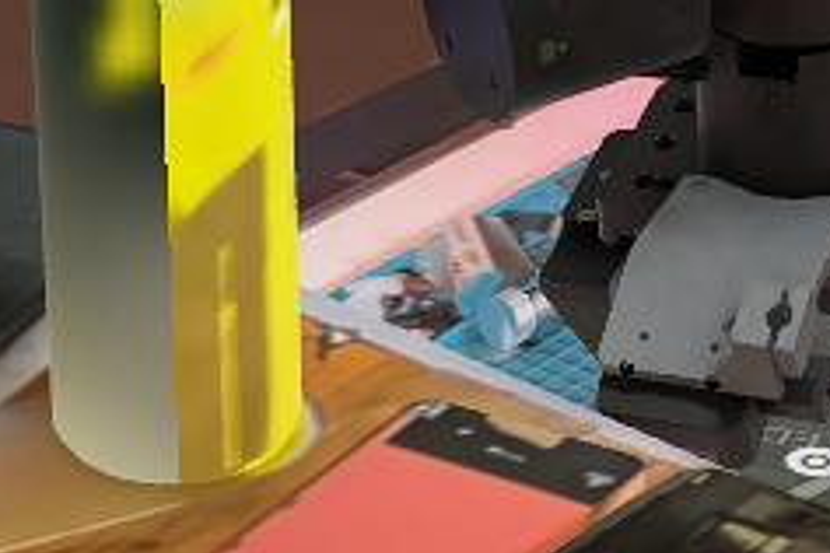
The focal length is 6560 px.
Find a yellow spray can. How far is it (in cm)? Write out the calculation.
Position in the image: (152, 341)
Edge pixels: (42, 243), (297, 235)
Size in pixels = √((297 − 42)² + (243 − 235)²) = 255 px
True size ≈ 6.5 cm
Distance = focal length × true size ÷ size in pixels = 6560 × 6.5 ÷ 255 = 167.2 cm
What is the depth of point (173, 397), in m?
1.687
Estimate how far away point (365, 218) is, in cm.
204.6
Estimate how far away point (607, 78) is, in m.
1.720
